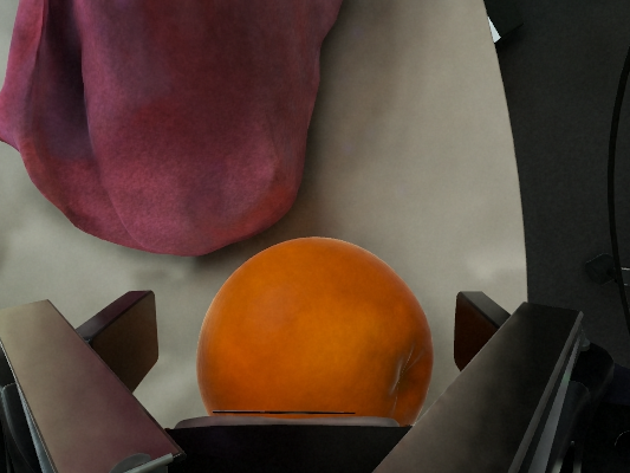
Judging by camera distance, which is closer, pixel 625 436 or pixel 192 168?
pixel 625 436

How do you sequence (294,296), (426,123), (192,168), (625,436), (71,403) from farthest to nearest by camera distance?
(426,123) > (192,168) > (294,296) > (625,436) > (71,403)

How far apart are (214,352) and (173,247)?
5.7 centimetres

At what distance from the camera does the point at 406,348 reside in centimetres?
12.5

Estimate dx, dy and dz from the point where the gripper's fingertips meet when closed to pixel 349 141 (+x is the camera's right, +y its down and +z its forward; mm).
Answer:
(16, -59, 33)

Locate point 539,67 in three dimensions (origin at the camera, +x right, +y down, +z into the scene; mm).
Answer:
(456, -342, 903)

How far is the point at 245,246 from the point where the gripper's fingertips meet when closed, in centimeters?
5.0

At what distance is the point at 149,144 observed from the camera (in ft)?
0.46

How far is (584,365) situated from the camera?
0.248 feet

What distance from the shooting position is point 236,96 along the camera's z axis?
5.52 inches

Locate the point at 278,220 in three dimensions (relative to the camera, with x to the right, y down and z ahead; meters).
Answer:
(-0.015, -0.006, 0.177)

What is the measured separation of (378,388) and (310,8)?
12.4 centimetres

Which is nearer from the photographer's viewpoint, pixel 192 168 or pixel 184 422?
pixel 184 422

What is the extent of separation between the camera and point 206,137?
0.469 feet

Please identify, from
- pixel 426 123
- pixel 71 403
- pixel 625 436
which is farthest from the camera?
pixel 426 123

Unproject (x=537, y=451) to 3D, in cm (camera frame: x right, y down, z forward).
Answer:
(2.2, 2.1, 4.4)

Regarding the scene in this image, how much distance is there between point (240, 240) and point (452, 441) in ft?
0.46

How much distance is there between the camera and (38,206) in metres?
0.18

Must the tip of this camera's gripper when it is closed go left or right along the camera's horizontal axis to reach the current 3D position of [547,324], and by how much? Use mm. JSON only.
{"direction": "right", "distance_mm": 40}

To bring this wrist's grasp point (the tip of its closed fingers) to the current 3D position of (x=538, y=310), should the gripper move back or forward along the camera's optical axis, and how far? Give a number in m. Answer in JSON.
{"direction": "back", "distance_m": 0.061}

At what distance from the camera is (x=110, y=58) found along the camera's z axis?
0.404 feet

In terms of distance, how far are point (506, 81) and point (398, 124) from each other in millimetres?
862

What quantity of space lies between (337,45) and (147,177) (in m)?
0.09

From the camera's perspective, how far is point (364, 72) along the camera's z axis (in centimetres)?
16.8

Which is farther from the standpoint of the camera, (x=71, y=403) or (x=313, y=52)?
(x=313, y=52)

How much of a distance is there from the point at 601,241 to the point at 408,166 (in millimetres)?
979

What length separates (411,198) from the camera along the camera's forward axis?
0.18 meters
